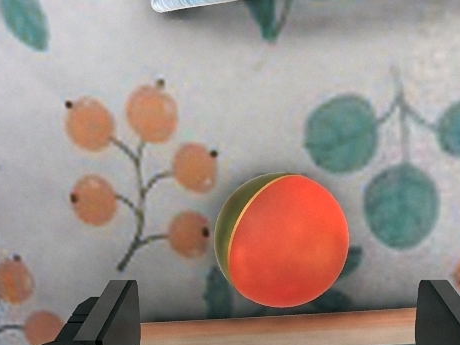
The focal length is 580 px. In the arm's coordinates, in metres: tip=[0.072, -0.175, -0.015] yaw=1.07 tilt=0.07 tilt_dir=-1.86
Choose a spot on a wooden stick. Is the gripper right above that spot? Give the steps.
Wooden stick: pixel (361, 331)
Where the gripper would land: (280, 269)
Gap right in the picture ≈ 0.033 m
Gap up in the picture ≈ -0.044 m
Picture right, in the arm's axes = (cos(yaw), sin(yaw)) = (cos(1.07), sin(1.07)) = (0.480, 0.877)
Picture up, in the arm's axes = (-sin(yaw), cos(yaw)) = (-0.877, 0.480)
Move = gap right × picture right + gap up × picture up = 0.033 × (0.480, 0.877) + (-0.044) × (-0.877, 0.480) = (0.054, 0.008) m
Target = tip + move = (0.072, -0.175) + (0.054, 0.008) = (0.126, -0.167) m
Length of the move = √(0.054² + 0.008²) = 0.055 m
Lined up (within 0.02 m)? 0.055 ≥ 0.02, so no
